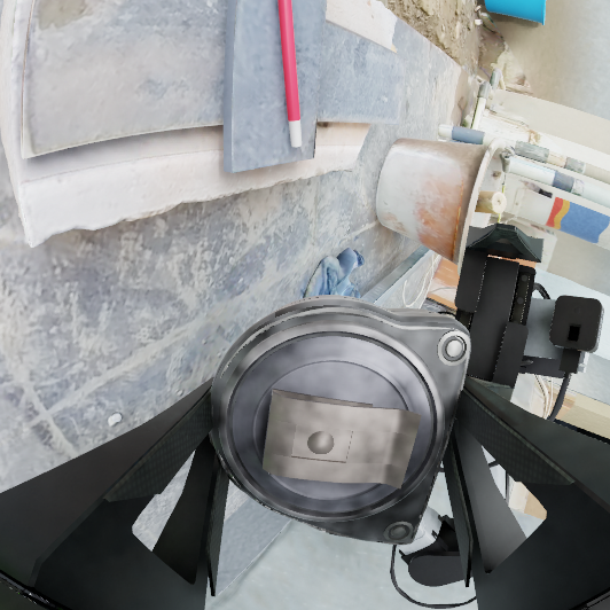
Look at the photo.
At what distance from the camera does the short grey tile near (265, 115) appear? 19.9 centimetres
Give the depth of the long metal bar near (413, 266) relative to the camera. 78.2 centimetres
Which sits further from the lens, the bucket near (413, 198) or the red marker pen near (287, 22)? the bucket
Say the depth of the long grey tile near (95, 81). 11.5 centimetres
Give me the range from the camera to pixel (273, 521). 60.1 centimetres
how far away is pixel (62, 18) from the camera in this shot 8.4 centimetres
distance from the short grey tile near (265, 115) to the long grey tile near (95, 81)? 11.4 centimetres
